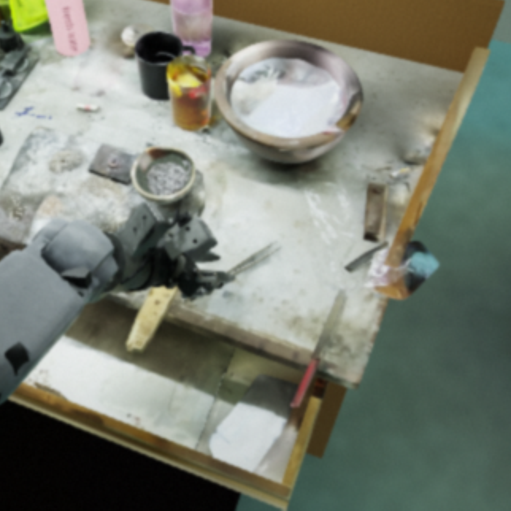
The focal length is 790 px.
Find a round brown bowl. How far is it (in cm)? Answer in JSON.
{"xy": [281, 124], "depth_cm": 123.5}
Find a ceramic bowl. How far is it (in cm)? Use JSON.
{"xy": [159, 157], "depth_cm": 122.3}
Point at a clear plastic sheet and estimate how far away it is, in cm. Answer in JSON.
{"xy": [327, 210], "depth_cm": 121.7}
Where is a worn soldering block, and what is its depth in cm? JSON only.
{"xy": [2, 226], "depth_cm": 120.0}
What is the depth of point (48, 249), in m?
0.876
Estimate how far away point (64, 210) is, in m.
1.197
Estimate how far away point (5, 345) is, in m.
0.722
